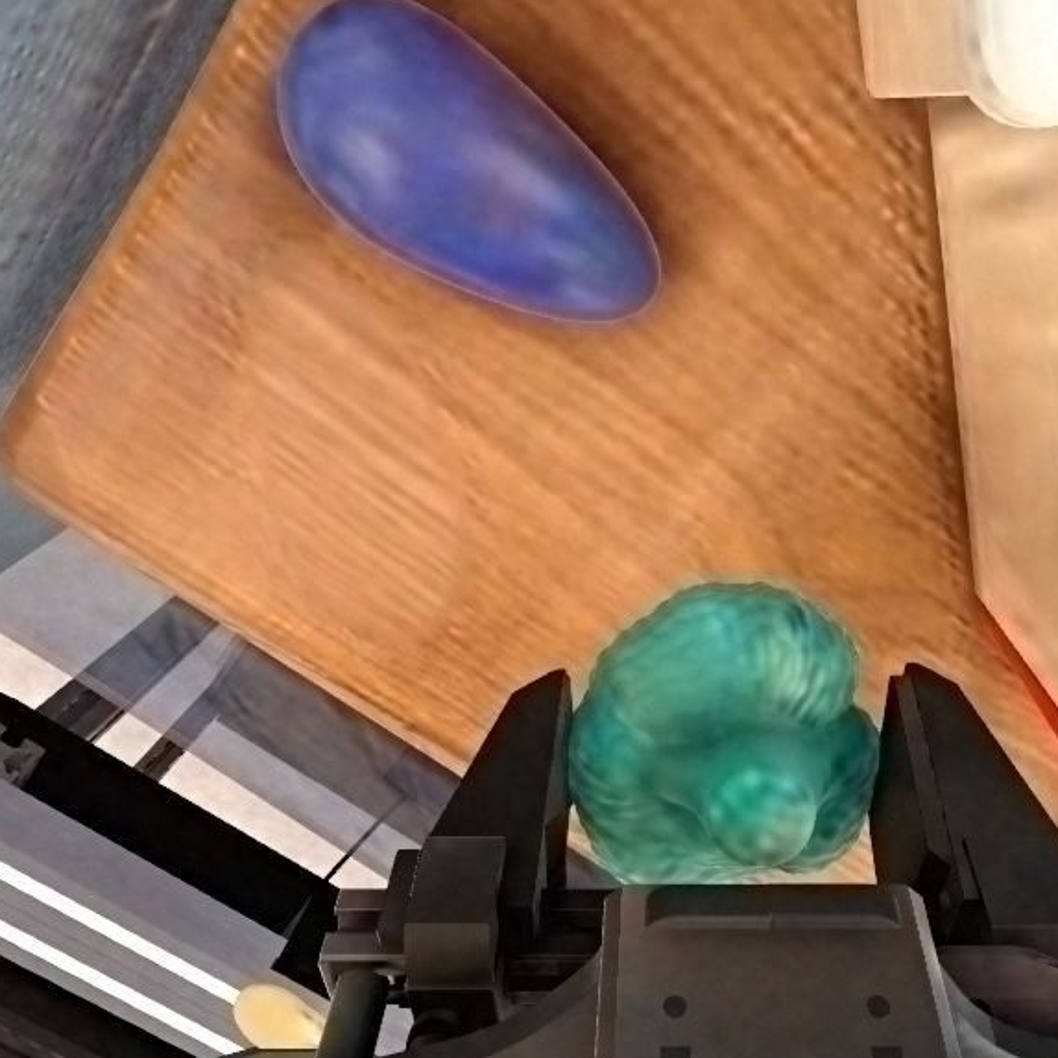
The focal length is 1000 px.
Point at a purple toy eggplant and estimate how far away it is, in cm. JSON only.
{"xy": [460, 192], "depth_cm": 17.0}
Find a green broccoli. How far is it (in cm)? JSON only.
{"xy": [685, 780], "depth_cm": 13.9}
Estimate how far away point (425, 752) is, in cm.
26.3
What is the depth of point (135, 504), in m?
0.234
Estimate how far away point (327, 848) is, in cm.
111.2
